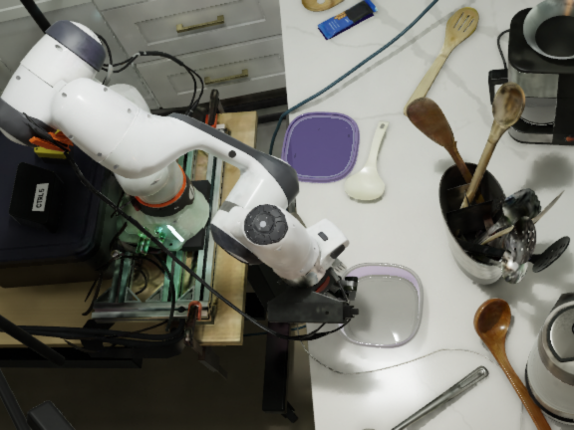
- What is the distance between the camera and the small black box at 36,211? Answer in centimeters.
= 183
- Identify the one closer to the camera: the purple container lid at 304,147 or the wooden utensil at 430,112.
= wooden utensil
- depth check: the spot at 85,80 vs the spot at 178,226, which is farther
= spot at 178,226
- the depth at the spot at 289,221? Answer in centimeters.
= 134
